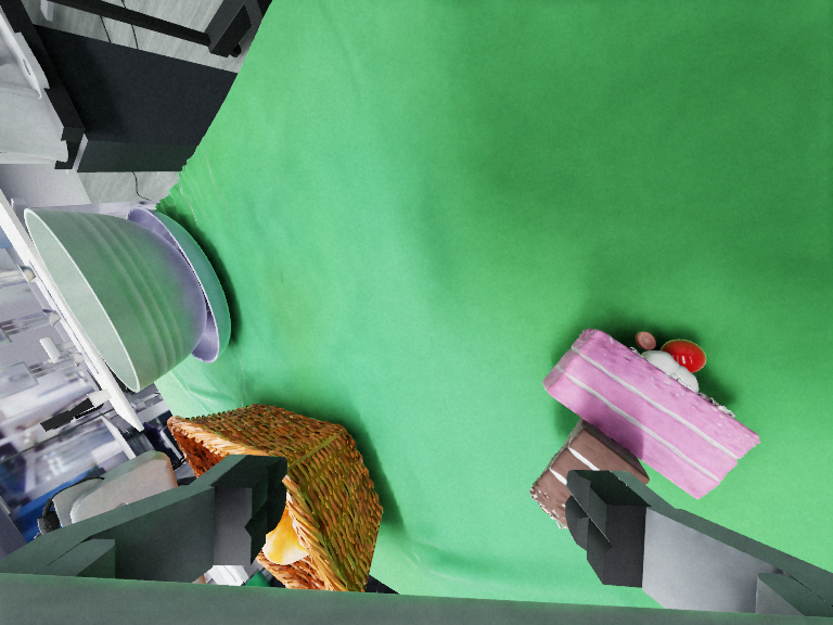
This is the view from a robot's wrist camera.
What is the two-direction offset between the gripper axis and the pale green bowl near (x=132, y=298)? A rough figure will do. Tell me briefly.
You'd move 0.26 m left and 0.06 m up.
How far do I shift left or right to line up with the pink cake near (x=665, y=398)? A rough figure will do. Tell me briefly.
It comes to 0.09 m right.
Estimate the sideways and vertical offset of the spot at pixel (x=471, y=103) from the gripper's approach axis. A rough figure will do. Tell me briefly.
It's 0.02 m right and 0.14 m up.
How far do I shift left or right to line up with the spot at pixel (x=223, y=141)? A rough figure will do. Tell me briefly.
It comes to 0.17 m left.
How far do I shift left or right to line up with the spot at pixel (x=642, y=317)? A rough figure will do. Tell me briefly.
It comes to 0.10 m right.
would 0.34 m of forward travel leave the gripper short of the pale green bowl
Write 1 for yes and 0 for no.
0
